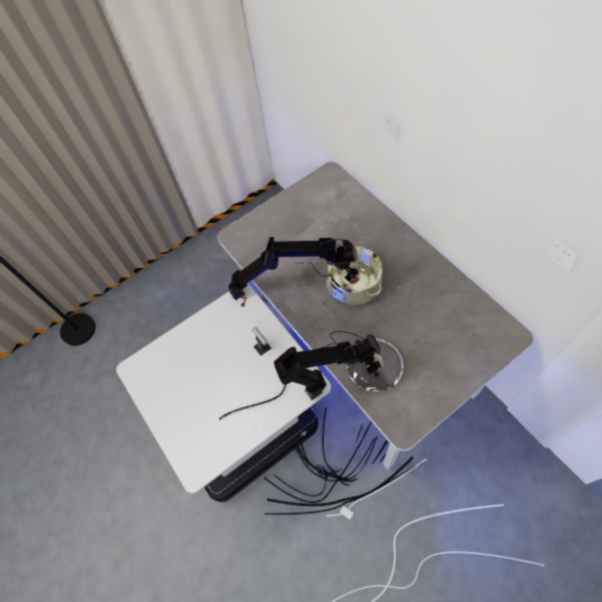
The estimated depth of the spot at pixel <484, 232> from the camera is two hundred three centimetres.
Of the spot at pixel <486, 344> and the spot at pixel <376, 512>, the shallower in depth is the spot at pixel <486, 344>.
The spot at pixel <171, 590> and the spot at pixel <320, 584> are seventy-four centimetres apart.
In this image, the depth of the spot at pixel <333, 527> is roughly two hundred fifty-five centimetres.
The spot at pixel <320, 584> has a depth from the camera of two hundred forty-three centimetres.
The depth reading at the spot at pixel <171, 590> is two hundred forty-seven centimetres.
